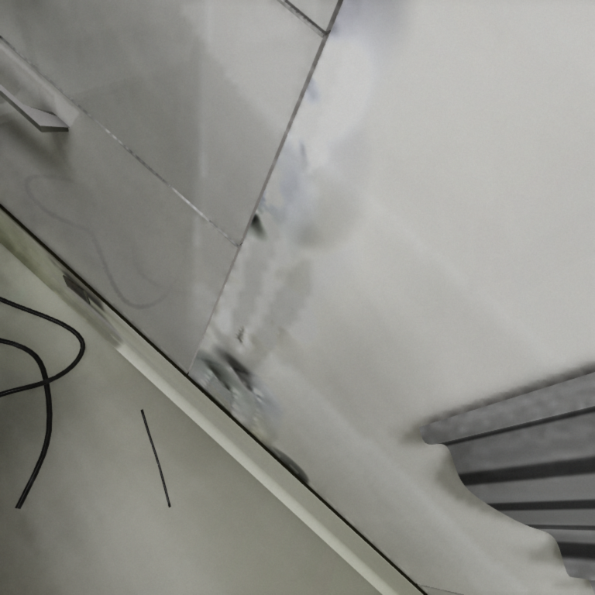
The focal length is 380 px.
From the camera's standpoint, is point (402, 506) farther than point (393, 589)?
No

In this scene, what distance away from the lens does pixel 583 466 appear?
25.2 cm

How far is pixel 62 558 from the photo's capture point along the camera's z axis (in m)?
0.57

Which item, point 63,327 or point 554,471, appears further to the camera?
point 63,327

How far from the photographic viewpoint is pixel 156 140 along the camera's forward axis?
32.7 centimetres

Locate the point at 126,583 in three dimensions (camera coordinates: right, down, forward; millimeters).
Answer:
(-266, 446, 585)

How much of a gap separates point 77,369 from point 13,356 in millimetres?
107

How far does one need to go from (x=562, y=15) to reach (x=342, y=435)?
425mm

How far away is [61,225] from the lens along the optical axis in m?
0.58

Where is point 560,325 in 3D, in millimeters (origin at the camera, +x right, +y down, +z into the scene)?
(154, 17, 219)

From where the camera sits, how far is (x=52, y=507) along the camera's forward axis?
596 millimetres

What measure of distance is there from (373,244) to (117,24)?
0.808ft

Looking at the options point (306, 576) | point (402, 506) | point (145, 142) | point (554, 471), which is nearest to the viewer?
point (554, 471)

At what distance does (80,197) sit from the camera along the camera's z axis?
480 millimetres

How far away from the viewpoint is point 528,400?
24.8 centimetres

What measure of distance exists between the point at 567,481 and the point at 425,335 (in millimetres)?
140

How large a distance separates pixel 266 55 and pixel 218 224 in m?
0.16

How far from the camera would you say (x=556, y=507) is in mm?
292

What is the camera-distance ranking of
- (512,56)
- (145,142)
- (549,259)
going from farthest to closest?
(145,142) > (549,259) > (512,56)

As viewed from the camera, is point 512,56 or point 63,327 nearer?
point 512,56

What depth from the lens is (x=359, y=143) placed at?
22.3cm

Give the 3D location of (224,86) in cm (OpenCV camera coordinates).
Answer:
(-4.9, -14.2, 25.3)

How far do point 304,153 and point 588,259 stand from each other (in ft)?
0.57
